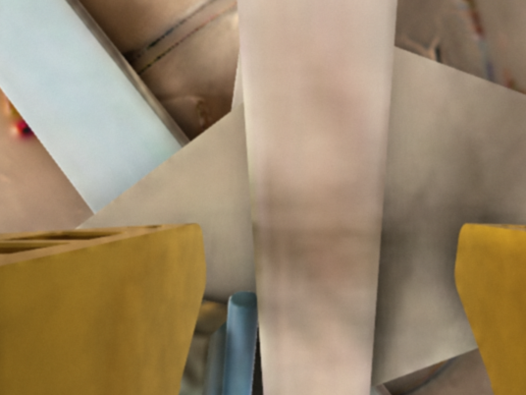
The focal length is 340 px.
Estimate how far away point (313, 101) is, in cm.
6.0
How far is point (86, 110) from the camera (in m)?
0.13
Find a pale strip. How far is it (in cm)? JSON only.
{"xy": [323, 7], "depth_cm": 5.5}
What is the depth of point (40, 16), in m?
0.13
